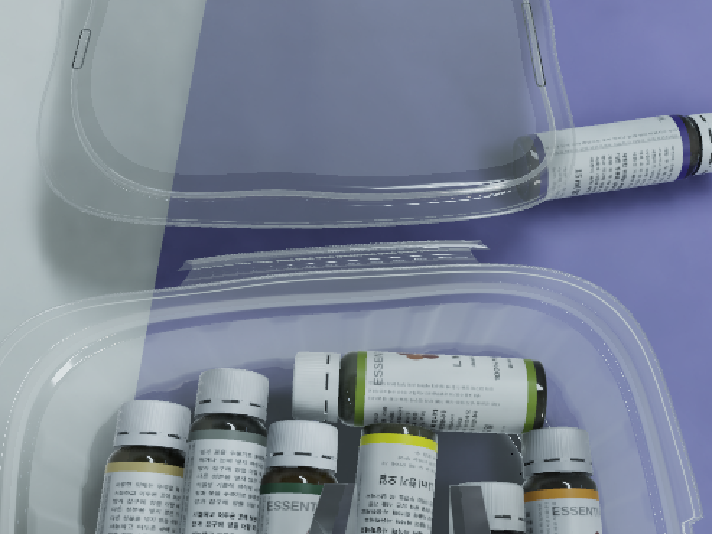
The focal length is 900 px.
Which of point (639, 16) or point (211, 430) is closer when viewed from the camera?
point (211, 430)

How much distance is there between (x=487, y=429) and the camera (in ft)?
0.906

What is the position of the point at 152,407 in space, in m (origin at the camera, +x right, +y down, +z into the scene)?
(-0.060, 0.042, 0.270)

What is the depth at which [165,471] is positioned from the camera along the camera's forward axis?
0.867ft

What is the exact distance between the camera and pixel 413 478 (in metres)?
0.262

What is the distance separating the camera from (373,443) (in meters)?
0.267

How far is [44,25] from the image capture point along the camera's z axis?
1.152 ft

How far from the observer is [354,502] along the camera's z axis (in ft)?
0.659

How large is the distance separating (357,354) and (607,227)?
11.0 centimetres

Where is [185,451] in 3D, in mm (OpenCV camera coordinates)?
(-51, 56, 275)

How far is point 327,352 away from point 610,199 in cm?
12.4

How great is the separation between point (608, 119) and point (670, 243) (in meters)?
0.055

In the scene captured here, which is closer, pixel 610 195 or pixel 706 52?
pixel 610 195

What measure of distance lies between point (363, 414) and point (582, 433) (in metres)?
0.068

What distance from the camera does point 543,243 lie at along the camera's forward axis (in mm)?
320

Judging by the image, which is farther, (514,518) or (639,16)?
(639,16)

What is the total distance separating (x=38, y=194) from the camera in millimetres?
325
